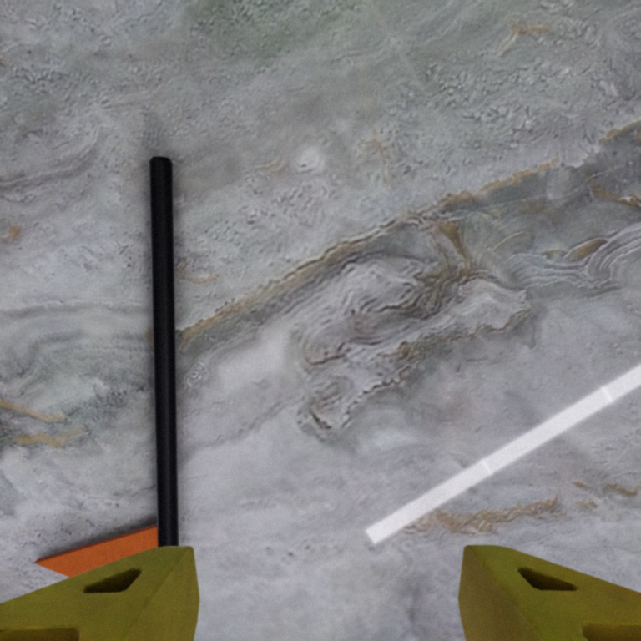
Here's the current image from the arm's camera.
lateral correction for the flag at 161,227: left
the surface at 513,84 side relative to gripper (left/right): right
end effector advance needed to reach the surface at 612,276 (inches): 5
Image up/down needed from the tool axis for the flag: up
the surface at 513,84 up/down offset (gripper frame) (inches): 4 up
